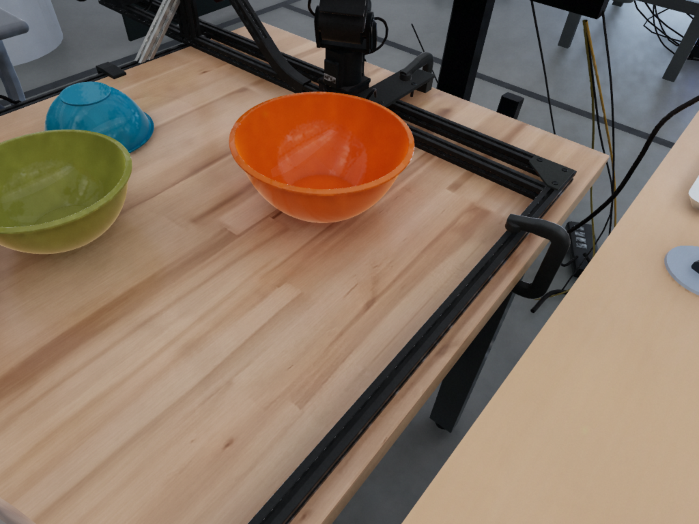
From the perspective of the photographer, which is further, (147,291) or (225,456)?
(147,291)

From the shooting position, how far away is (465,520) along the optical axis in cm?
35.4

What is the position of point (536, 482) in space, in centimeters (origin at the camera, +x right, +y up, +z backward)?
(14.1, -16.6, -37.5)

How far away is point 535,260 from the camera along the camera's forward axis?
1.856m

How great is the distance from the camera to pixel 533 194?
0.687m

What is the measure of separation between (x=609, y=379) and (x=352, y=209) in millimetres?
309

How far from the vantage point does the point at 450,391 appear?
49.15 inches

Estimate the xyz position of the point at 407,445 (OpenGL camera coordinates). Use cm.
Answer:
(15.7, -49.4, -134.0)

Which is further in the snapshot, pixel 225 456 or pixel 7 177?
pixel 7 177

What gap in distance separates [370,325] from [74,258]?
1.142ft

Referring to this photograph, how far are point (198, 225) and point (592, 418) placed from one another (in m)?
0.475

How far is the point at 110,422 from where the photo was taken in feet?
1.437

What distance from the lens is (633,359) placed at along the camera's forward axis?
0.456 metres

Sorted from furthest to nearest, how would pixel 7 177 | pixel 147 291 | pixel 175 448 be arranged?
pixel 7 177, pixel 147 291, pixel 175 448

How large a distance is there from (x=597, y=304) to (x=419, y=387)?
19.9cm

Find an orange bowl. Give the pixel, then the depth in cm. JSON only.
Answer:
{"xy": [356, 145], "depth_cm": 68.9}

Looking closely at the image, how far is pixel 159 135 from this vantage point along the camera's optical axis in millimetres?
754

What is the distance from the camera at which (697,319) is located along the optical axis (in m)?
0.492

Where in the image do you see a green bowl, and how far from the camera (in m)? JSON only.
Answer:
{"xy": [52, 193], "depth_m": 0.623}
